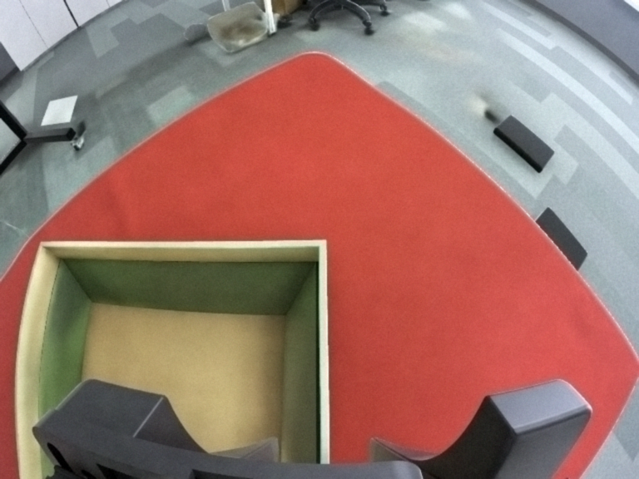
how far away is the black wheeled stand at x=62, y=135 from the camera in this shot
50.2 inches.

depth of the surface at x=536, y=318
9.1 inches.

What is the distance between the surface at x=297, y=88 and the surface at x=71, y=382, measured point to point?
16.4 inches.

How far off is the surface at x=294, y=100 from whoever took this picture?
13.9 inches.

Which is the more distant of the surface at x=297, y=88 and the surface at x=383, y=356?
The surface at x=297, y=88.

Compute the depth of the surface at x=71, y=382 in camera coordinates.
8.0 inches.

